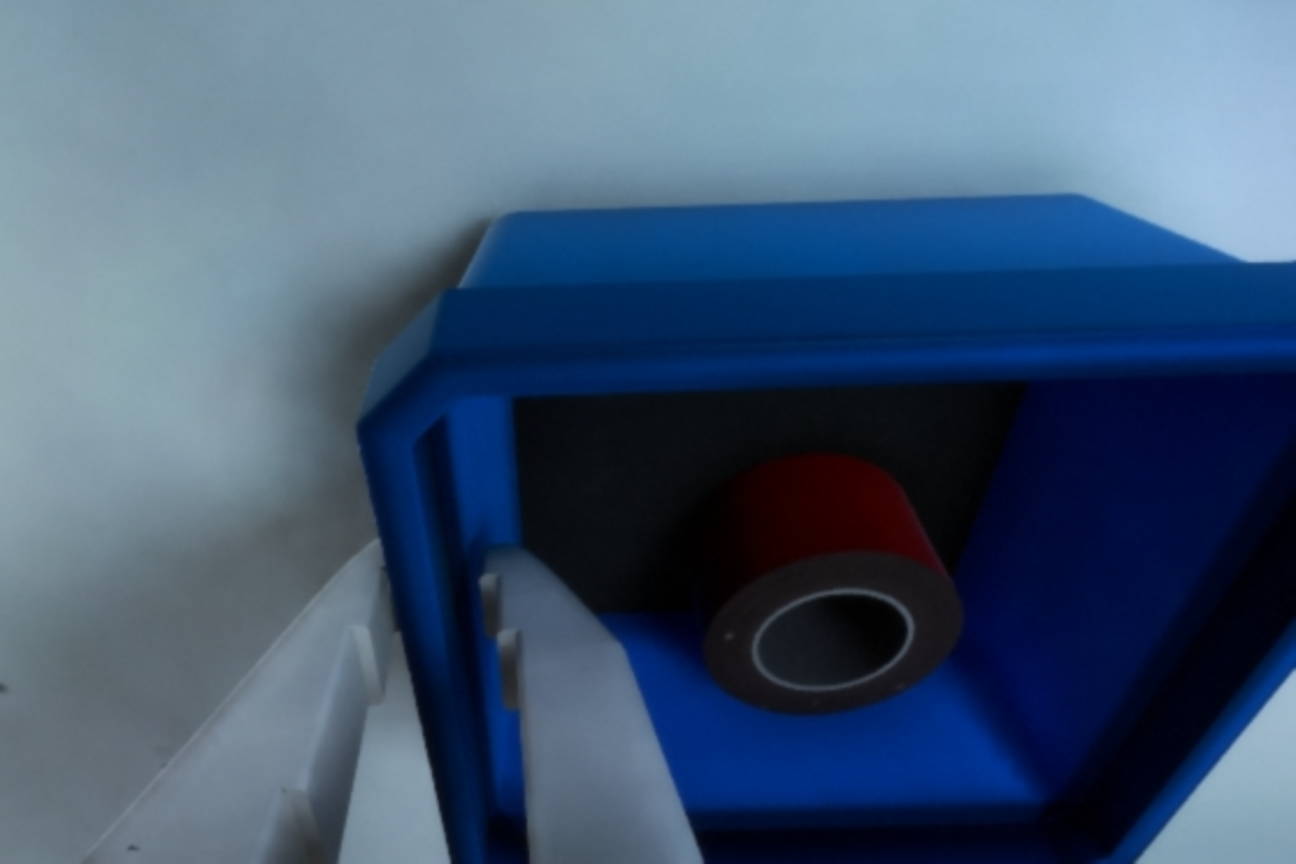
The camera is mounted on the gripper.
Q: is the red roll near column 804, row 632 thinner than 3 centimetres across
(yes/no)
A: No
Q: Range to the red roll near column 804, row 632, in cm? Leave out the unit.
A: 15.8
